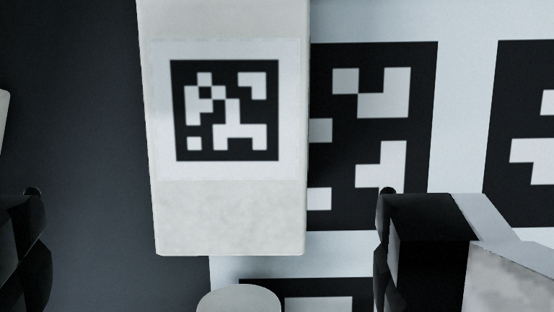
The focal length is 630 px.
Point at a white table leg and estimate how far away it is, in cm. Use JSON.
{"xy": [213, 92], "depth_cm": 11.3}
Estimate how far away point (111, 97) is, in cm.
14.4
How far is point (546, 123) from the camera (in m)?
0.146
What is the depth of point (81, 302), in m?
0.164
